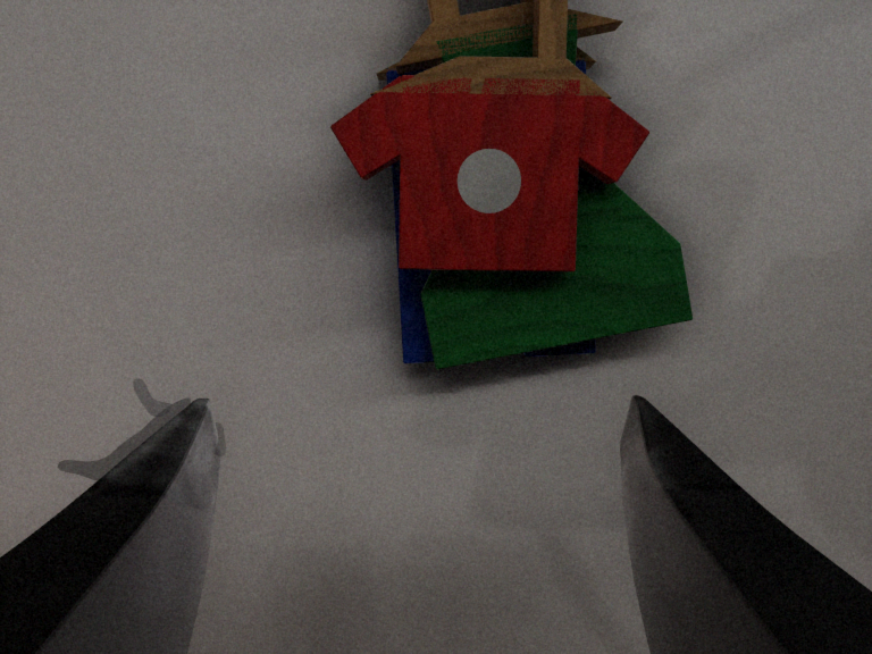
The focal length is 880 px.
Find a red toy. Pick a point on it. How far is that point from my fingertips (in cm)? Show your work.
Where the fingertips would meet: pixel (421, 429), depth ≈ 11.3 cm
Red toy: pixel (466, 144), depth ≈ 13.7 cm
Forward = object depth - fingertip depth = 13.7 - 11.3 = 2.4 cm
Right of the fingertips ≈ 0.7 cm
Down from the fingertips ≈ -4.1 cm
Distance = sqrt(forward^2 + right^2 + down^2) = sqrt(2.4^2 + 0.7^2 + (-4.1)^2) = 4.8 cm
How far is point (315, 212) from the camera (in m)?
0.159
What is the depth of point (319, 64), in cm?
15.7
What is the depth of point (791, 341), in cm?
16.2
